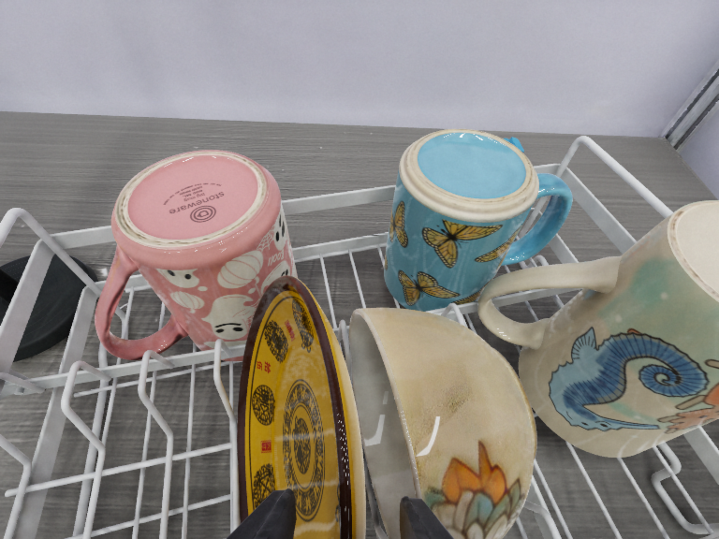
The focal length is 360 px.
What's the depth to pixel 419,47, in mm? 477
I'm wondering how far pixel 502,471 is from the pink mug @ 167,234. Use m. 0.172
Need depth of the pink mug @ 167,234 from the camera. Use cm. 17.1
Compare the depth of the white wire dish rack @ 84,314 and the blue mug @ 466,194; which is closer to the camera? blue mug
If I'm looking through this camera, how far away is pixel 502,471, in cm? 12.1
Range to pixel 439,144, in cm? 22.9
